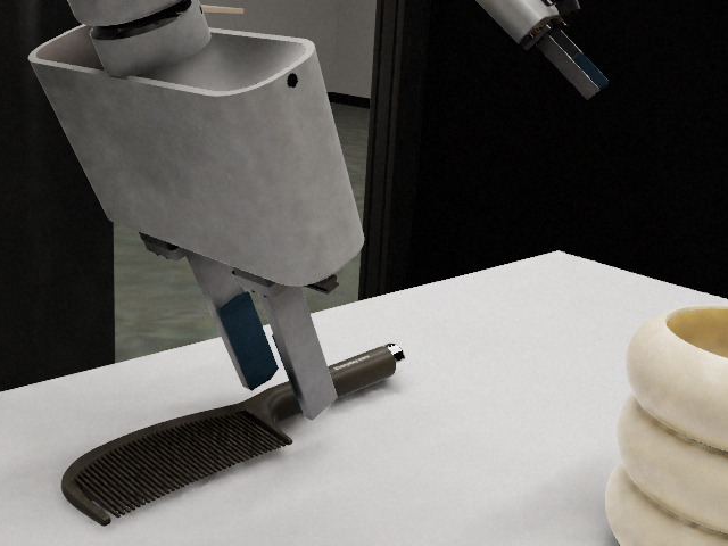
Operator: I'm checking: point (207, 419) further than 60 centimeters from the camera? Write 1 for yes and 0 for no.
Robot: 0
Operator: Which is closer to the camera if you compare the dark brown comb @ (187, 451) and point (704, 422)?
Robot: point (704, 422)
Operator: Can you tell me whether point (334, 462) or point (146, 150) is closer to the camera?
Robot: point (146, 150)
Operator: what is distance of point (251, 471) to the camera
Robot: 45.2 centimeters
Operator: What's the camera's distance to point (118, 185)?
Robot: 44.3 centimeters
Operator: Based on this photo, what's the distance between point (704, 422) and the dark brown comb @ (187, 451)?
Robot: 23.4 centimeters
